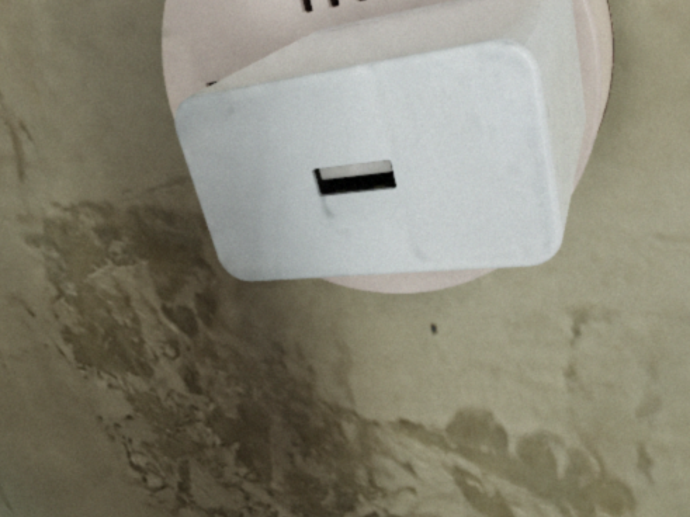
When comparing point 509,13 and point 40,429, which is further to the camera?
point 40,429

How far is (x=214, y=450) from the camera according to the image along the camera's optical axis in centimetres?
27.9

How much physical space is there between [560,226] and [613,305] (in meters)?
0.104

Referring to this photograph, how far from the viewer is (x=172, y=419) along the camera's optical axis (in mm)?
280

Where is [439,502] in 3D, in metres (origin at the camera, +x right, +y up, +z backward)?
(0.031, -0.081, -0.245)

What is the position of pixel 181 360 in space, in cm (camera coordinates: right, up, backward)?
(-5.9, -3.7, -26.2)

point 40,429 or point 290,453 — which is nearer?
point 290,453

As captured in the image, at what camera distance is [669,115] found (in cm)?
16.2

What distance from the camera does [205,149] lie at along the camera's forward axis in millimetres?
107

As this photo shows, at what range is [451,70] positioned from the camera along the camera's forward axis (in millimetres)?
89

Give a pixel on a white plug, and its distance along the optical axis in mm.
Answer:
(413, 187), 99 mm

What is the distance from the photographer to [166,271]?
24.4cm

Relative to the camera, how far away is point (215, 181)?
10.9 cm

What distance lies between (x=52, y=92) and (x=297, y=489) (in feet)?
0.537

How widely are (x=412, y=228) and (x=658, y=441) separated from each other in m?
0.138

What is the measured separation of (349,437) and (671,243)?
0.406ft

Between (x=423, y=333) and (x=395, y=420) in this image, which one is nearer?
(x=423, y=333)

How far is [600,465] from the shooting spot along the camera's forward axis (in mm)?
213
